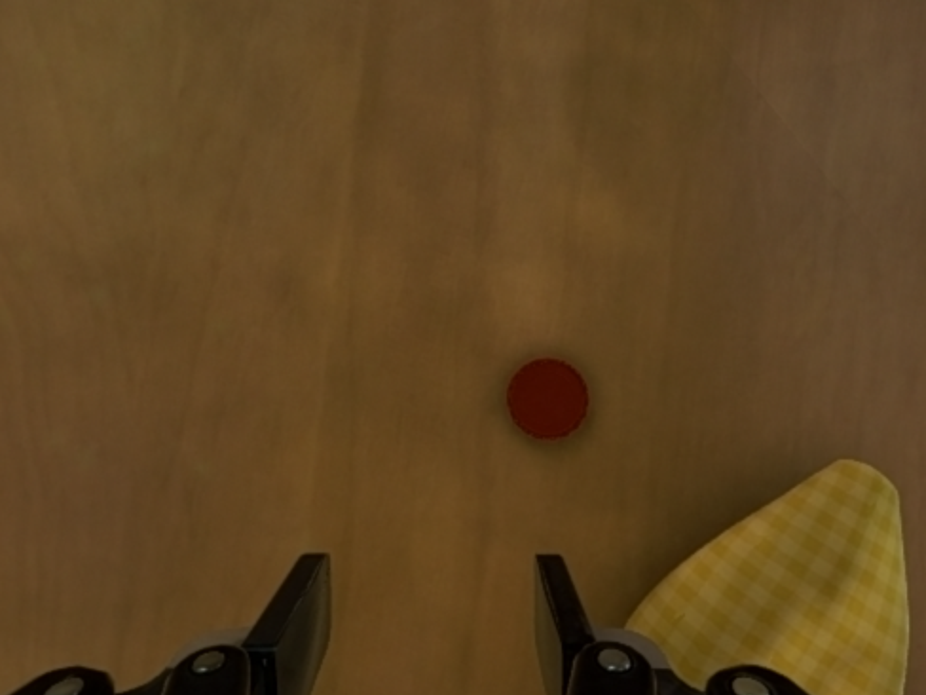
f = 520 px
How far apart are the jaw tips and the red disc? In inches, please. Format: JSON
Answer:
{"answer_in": 3.5}
